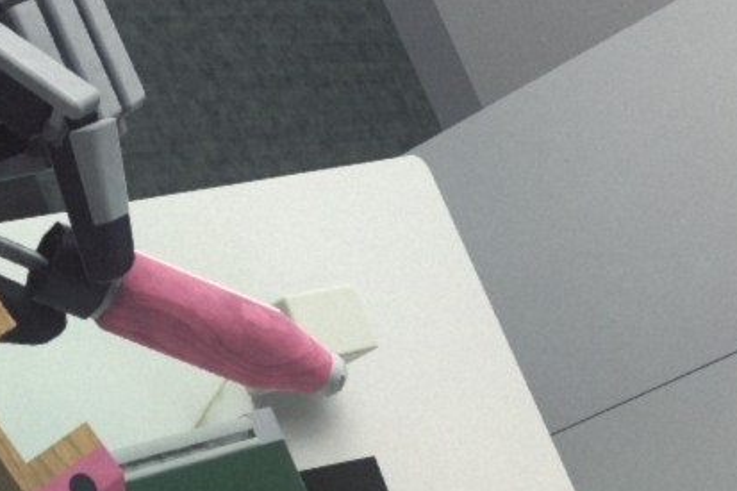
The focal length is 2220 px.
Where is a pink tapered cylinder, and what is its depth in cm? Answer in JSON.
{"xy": [250, 338], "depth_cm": 69.4}
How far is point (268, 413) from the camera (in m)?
1.510
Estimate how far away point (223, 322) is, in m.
0.690
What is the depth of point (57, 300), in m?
0.675
